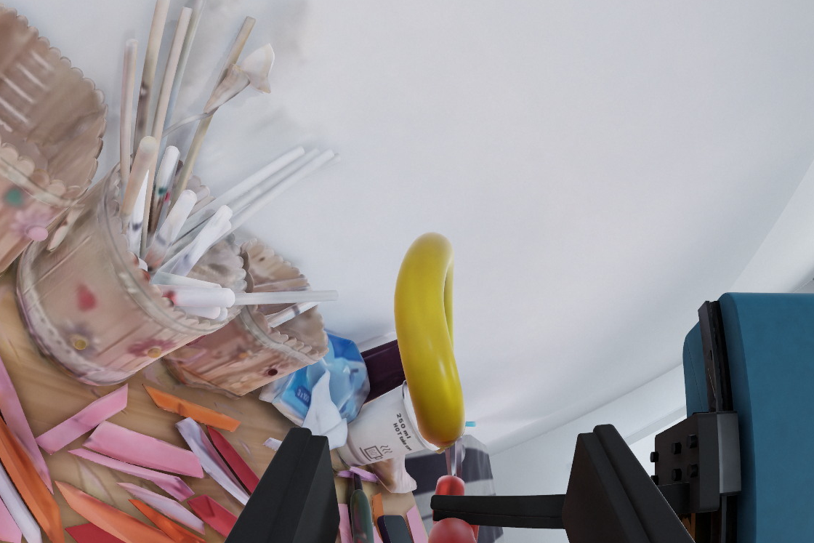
I can touch the white marker pen at (185,203) with my fingertips by moving 126 mm left, 36 mm up and 138 mm forward.
The approach-axis offset between the TCP and the orange strip at (33,496) is 42 mm.
The orange strip at (33,496) is positioned to the gripper's left.
Measured from the fingertips, the surface at (767,366) is 93 mm away.
